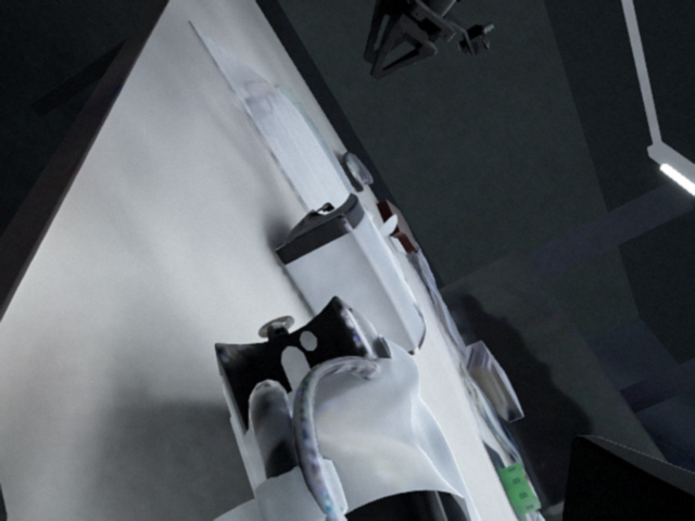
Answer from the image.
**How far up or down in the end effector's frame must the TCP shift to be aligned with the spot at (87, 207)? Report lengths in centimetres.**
2.4 centimetres down

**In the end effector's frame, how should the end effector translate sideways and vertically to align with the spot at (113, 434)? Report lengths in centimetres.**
11.1 centimetres to the left, 11.9 centimetres down

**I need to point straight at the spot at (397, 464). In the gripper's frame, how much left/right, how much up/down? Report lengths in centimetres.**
3.1 centimetres to the right, 11.0 centimetres down

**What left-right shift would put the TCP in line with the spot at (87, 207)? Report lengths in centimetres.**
15.9 centimetres to the left

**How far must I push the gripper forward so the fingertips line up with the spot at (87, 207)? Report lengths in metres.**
0.296 metres

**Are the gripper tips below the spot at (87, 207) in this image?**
yes

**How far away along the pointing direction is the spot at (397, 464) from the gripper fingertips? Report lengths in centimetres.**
15.2 centimetres

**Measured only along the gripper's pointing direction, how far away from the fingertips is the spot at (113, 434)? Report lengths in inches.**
7.4 inches

